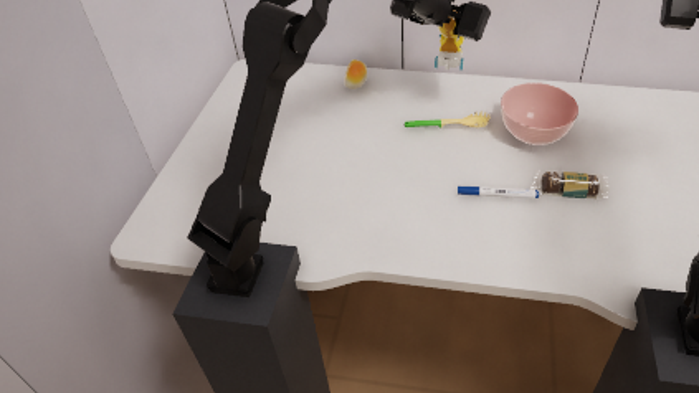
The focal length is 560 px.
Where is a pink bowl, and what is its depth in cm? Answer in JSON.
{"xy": [557, 113], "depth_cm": 114.1}
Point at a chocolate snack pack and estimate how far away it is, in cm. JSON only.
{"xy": [572, 190], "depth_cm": 99.6}
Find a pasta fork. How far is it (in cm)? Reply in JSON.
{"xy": [475, 121], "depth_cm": 116.6}
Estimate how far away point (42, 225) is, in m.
0.80
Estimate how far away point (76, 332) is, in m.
0.90
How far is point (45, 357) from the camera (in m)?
0.83
